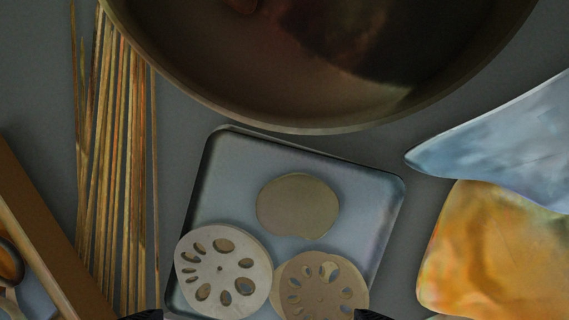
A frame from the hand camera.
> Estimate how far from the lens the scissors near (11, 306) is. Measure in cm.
32.3 cm.
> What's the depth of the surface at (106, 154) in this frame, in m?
Somewhere near 0.341 m.
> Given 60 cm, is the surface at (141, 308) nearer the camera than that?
Yep.
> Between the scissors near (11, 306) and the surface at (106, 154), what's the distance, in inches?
About 5.5 in.
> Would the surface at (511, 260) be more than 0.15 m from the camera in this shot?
Yep.
